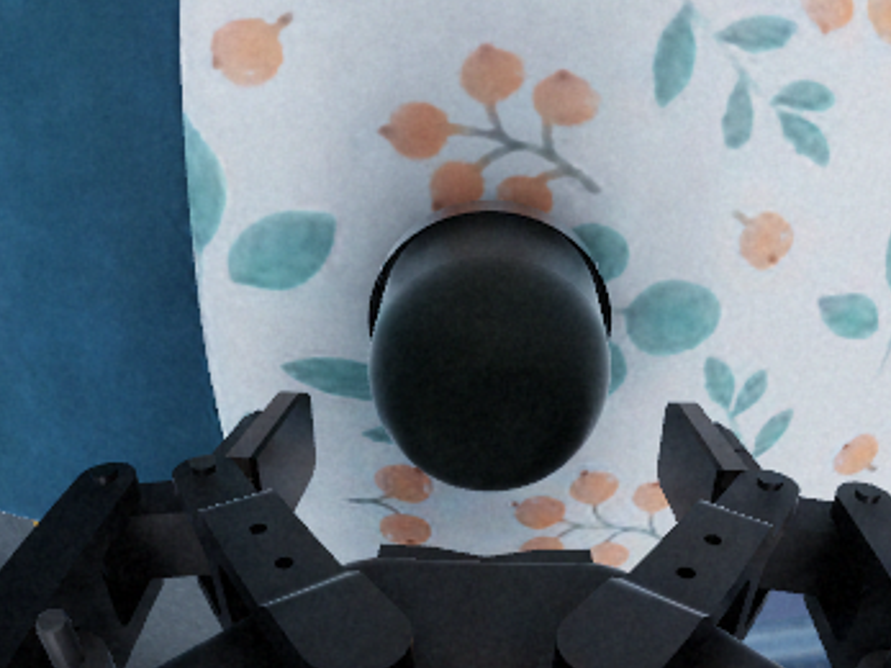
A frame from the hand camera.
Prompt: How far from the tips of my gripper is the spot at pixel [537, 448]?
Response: Approx. 2.1 centimetres.

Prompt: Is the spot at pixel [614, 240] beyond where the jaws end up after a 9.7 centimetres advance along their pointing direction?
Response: No.

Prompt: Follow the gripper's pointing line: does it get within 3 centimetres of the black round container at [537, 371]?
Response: Yes.

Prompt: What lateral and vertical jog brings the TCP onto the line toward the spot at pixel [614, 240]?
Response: Right: 4.4 centimetres and up: 3.6 centimetres.

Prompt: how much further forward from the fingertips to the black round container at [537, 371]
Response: Approx. 0.6 centimetres.

